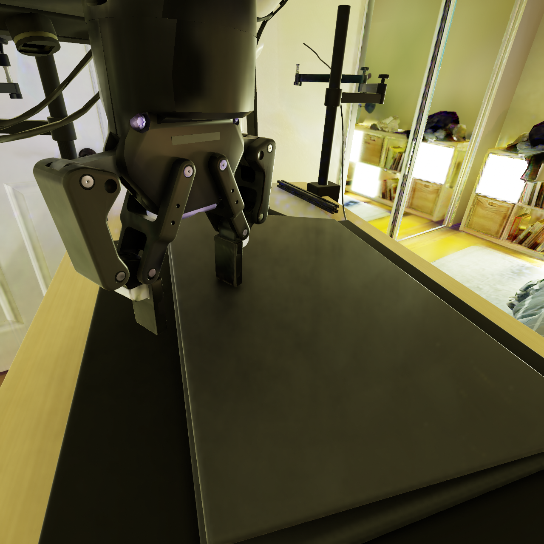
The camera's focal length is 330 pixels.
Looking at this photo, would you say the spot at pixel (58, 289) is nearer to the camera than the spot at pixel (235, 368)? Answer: No.
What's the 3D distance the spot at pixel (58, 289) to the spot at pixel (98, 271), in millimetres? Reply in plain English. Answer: distance from the spot at pixel (58, 289) to the spot at pixel (98, 271) is roughly 412 millimetres
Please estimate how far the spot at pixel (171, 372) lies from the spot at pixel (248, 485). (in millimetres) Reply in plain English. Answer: Taking depth into account, the spot at pixel (171, 372) and the spot at pixel (248, 485) are 131 millimetres apart.
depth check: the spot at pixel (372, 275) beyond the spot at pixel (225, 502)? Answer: Yes.
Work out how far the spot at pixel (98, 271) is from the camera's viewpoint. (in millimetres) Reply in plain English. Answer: The spot at pixel (98, 271) appears at a camera distance of 149 millimetres.
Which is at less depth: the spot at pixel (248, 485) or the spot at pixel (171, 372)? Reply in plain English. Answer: Between the spot at pixel (248, 485) and the spot at pixel (171, 372), the one that comes first in depth is the spot at pixel (248, 485).
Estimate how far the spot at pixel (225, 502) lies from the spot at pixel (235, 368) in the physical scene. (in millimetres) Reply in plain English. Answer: The vector from the spot at pixel (235, 368) to the spot at pixel (225, 502) has a length of 67 millimetres.
